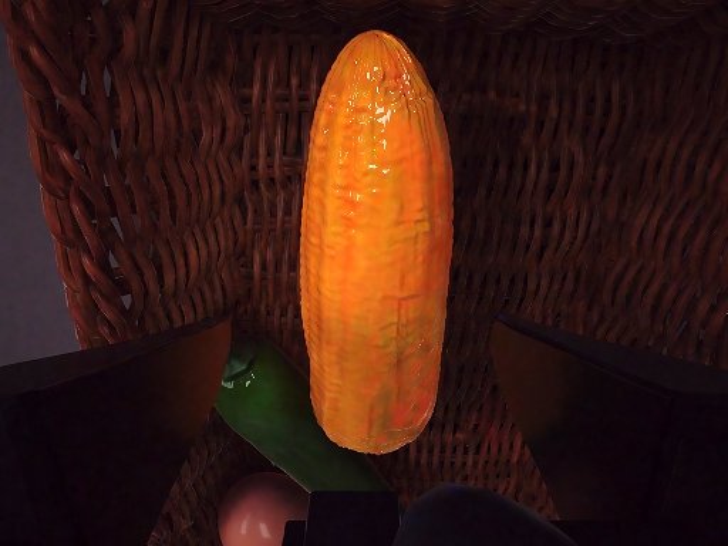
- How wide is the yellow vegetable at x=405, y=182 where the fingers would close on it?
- about 4.5 centimeters
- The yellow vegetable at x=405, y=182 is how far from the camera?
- about 14.8 centimeters
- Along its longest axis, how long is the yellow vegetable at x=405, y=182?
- about 12.6 centimeters
